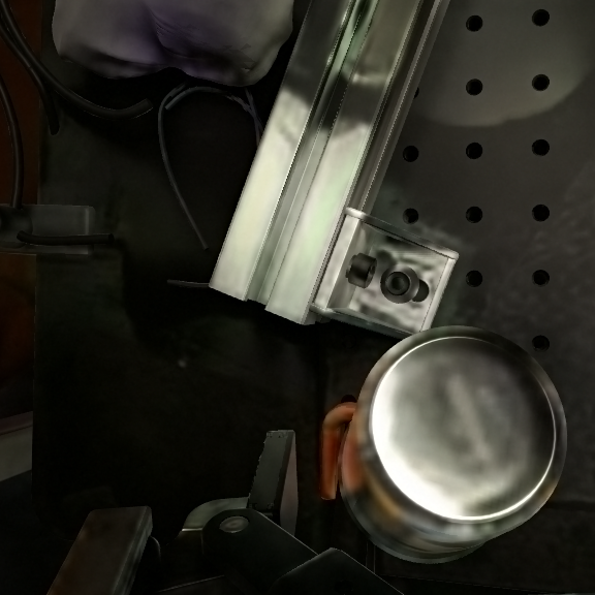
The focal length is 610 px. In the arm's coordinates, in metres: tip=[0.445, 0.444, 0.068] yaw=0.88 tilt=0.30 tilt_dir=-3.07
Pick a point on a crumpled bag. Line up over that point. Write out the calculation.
Crumpled bag: pixel (229, 44)
Where the gripper would land: (465, 396)
Gap right in the image ≈ -0.088 m
Gap up in the image ≈ 0.139 m
Image right, in the arm's axes = (cos(yaw), sin(yaw)) = (cos(0.88), sin(0.88)) = (0.637, 0.771)
Image up, in the arm's axes = (-sin(yaw), cos(yaw)) = (-0.771, 0.637)
Move = gap right × image right + gap up × image up = -0.088 × (0.637, 0.771) + 0.139 × (-0.771, 0.637) = (-0.163, 0.021) m
Target = tip + move = (0.445, 0.444) + (-0.163, 0.021) = (0.282, 0.465) m
Distance to move = √((-0.163)² + 0.021²) = 0.164 m
Lined up already (within 0.02 m)? 0.164 ≥ 0.02, so no
